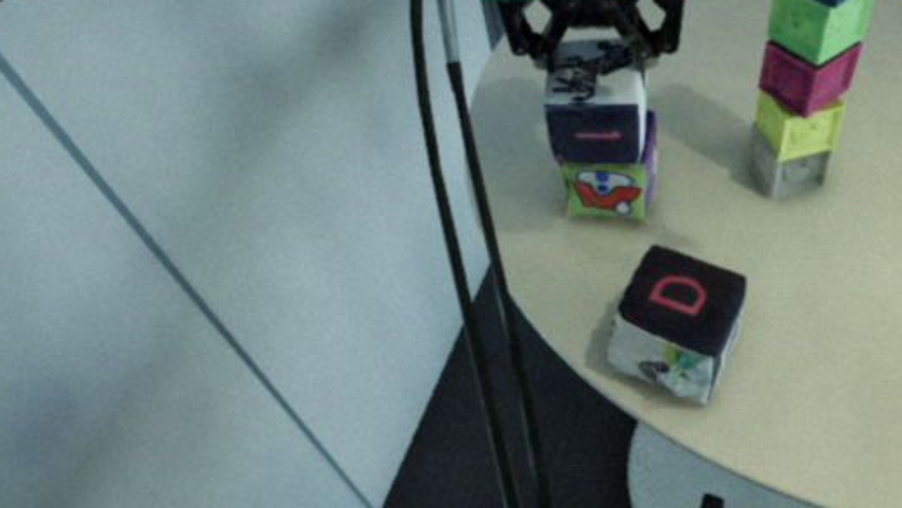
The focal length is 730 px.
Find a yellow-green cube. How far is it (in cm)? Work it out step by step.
Pixel: (824, 124)
Edge pixels: (756, 124), (837, 131)
Size in pixels = sqrt((837 - 756)^2 + (131 - 124)^2) = 81 px
Actual size: about 7.4 cm
Depth = focal length * actual size / size in pixels = 730 * 7.4 / 81 = 66.7 cm
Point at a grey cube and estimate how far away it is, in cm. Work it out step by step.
Pixel: (802, 174)
Edge pixels: (749, 155), (823, 182)
Size in pixels = sqrt((823 - 749)^2 + (182 - 155)^2) = 79 px
Actual size: about 7.5 cm
Depth = focal length * actual size / size in pixels = 730 * 7.5 / 79 = 69.3 cm
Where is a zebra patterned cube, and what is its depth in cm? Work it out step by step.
Pixel: (598, 126)
Edge pixels: (595, 40), (595, 163)
Size in pixels = 163 - 40 = 123 px
Actual size: about 10.4 cm
Depth = focal length * actual size / size in pixels = 730 * 10.4 / 123 = 61.7 cm
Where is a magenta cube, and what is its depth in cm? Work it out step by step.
Pixel: (791, 68)
Edge pixels: (759, 78), (851, 80)
Size in pixels = sqrt((851 - 759)^2 + (80 - 78)^2) = 92 px
Actual size: about 7.7 cm
Depth = focal length * actual size / size in pixels = 730 * 7.7 / 92 = 61.1 cm
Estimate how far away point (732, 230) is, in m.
0.689
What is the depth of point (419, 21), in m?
0.300
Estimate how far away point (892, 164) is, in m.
0.720
